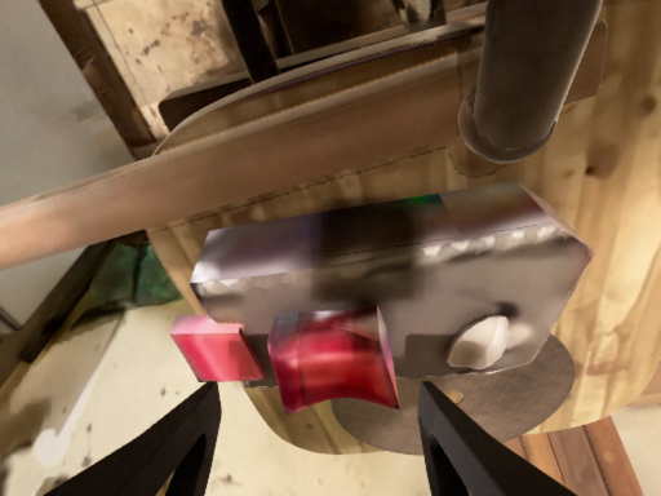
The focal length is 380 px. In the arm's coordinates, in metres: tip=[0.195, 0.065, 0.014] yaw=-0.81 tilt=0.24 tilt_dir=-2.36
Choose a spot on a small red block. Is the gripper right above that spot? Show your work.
Small red block: pixel (360, 370)
Going straight down, the gripper lands at: (321, 291)
Offset right in the image ≈ 0.015 m
Offset up in the image ≈ -0.014 m
Image right, in the arm's axes = (cos(yaw), sin(yaw)) = (cos(-0.81), sin(-0.81)) = (0.689, -0.724)
Image up, in the arm's axes = (-sin(yaw), cos(yaw)) = (0.724, 0.689)
Move = offset right × image right + offset up × image up = 0.015 × (0.689, -0.724) + (-0.014) × (0.724, 0.689) = (0.000, -0.021) m
New position = tip + move = (0.195, 0.065) + (0.000, -0.021) = (0.195, 0.044) m
Length of the move = √(0.000² + (-0.021)²) = 0.021 m
Lined up (within 0.02 m)? 0.021 ≥ 0.02, so no
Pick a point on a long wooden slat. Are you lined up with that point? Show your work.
Long wooden slat: pixel (402, 125)
Going straight down, the gripper lands at: (321, 291)
Offset right in the image ≈ 0.032 m
Offset up in the image ≈ 0.059 m
Image right, in the arm's axes = (cos(yaw), sin(yaw)) = (cos(-0.81), sin(-0.81)) = (0.689, -0.724)
Image up, in the arm's axes = (-sin(yaw), cos(yaw)) = (0.724, 0.689)
Move = offset right × image right + offset up × image up = 0.032 × (0.689, -0.724) + 0.059 × (0.724, 0.689) = (0.065, 0.017) m
New position = tip + move = (0.195, 0.065) + (0.065, 0.017) = (0.260, 0.082) m
Length of the move = √(0.065² + 0.017²) = 0.067 m
Lined up (within 0.02 m)? 0.067 ≥ 0.02, so no
